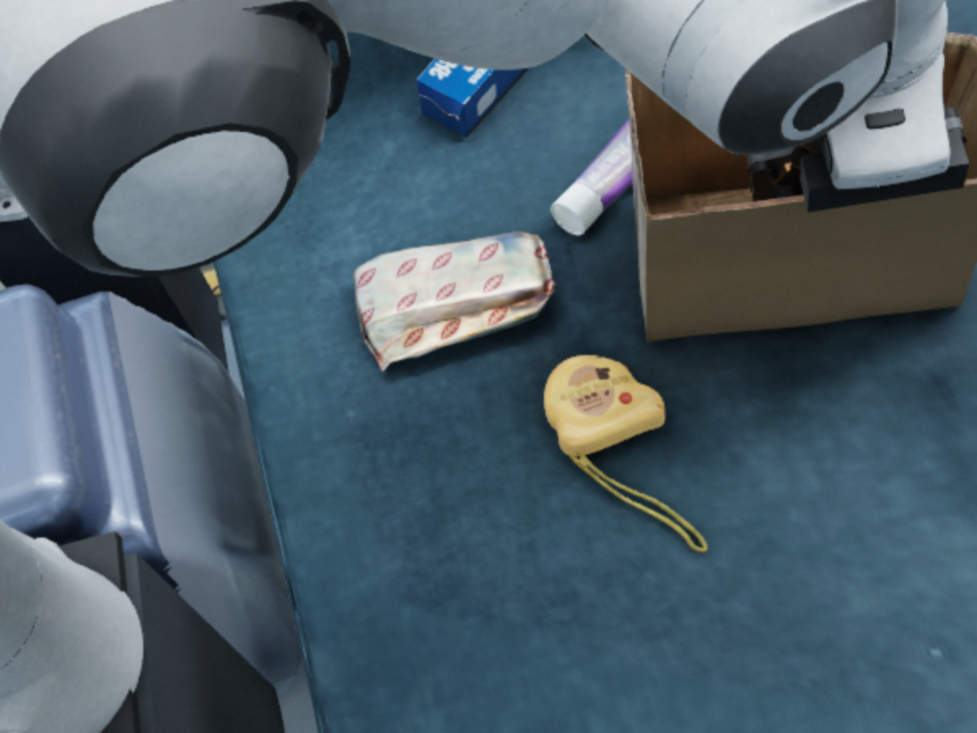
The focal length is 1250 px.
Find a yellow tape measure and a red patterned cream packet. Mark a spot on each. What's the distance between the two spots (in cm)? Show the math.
Yellow tape measure: at (583, 393), depth: about 90.4 cm
Red patterned cream packet: at (463, 295), depth: about 95.8 cm
Offset in the image plane: about 11.0 cm
Depth offset = 95.8 - 90.4 = 5.4 cm
Total distance = sqrt(offset in the image plane^2 + depth offset^2) = sqrt(11.0^2 + 5.4^2) = 12.3 cm
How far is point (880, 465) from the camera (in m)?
0.873
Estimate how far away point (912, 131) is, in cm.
72.1
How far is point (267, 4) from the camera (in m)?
0.391
